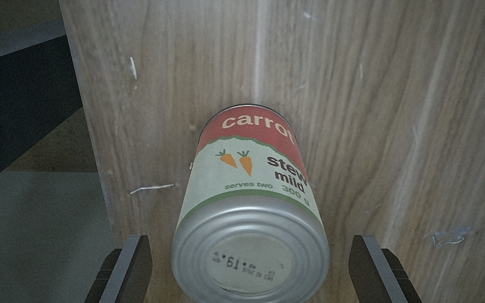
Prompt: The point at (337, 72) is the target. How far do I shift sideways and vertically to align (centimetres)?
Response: Right: 5.3 cm, up: 5.1 cm

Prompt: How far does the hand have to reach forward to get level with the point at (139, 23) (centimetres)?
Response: Approximately 8.7 cm

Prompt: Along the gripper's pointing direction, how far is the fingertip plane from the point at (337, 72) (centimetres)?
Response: Approximately 8.7 cm

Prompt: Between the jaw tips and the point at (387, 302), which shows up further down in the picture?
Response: The point at (387, 302)

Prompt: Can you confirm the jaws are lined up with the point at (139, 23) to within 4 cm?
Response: No

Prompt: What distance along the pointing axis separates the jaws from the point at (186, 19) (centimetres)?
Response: Approximately 8.7 cm

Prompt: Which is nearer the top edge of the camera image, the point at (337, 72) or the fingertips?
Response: The point at (337, 72)

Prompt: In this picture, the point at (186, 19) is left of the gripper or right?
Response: Left

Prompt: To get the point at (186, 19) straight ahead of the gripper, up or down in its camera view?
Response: Up

